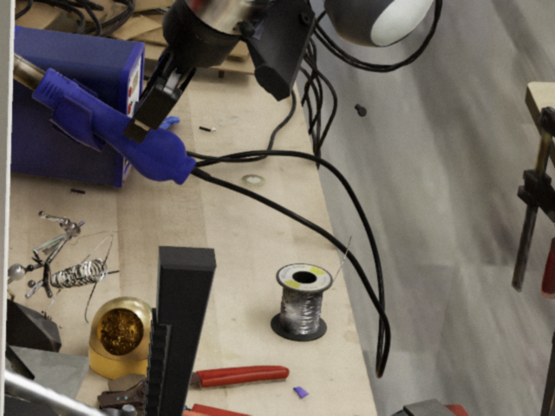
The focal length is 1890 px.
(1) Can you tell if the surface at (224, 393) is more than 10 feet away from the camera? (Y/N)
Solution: N
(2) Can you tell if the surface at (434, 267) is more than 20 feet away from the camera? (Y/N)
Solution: N
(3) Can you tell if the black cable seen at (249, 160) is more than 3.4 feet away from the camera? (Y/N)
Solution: Y
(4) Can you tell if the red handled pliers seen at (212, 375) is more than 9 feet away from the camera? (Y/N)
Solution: N
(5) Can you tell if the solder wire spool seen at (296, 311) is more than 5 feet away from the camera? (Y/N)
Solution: Y
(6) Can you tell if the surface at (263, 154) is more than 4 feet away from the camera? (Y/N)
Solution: Y
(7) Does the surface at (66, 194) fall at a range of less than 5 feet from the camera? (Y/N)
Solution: N
